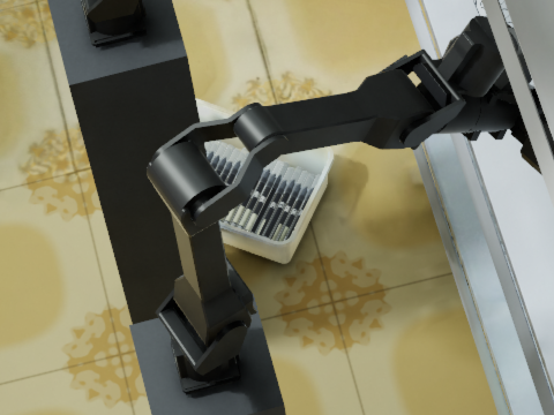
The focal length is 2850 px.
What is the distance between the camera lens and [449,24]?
10.689ft

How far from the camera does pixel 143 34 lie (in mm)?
3276

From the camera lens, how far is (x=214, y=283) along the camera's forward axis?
289.5 cm

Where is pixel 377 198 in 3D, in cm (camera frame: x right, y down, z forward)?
(14.2, -1.2, 400.5)

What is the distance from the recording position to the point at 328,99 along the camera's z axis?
2805 mm

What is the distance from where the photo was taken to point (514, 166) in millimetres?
3165

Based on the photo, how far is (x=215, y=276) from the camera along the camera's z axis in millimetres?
2885

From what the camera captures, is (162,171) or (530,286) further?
(530,286)

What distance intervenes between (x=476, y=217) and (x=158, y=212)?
1.606 feet

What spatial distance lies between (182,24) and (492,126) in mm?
1287

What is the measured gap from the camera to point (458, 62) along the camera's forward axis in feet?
9.36

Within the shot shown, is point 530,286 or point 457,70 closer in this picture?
point 457,70

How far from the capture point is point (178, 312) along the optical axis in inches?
118.95

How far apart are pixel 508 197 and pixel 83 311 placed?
3.194 feet

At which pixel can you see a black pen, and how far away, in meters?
(267, 189), 3.991 meters

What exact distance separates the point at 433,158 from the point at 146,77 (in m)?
0.69

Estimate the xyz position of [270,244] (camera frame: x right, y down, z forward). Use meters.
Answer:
(-0.009, 0.051, 3.893)

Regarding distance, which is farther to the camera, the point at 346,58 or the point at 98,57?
the point at 346,58
